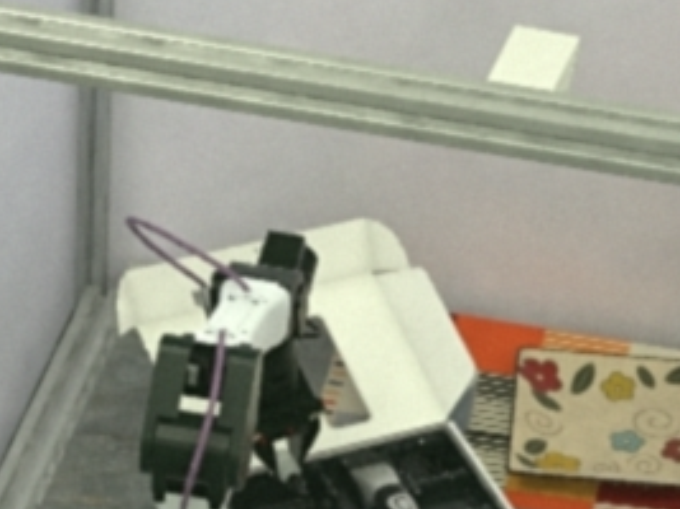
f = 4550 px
Compute the depth of the beige square plate at pixel (655, 413) in camera coordinates. A rough figure will do.
=> 15 feet.
Estimate depth: the spot at (166, 69). A rough figure will do.
=> 11 feet.
Depth-wise, which is further back, the spot at (668, 166) or the spot at (469, 421)?
=> The spot at (469, 421).
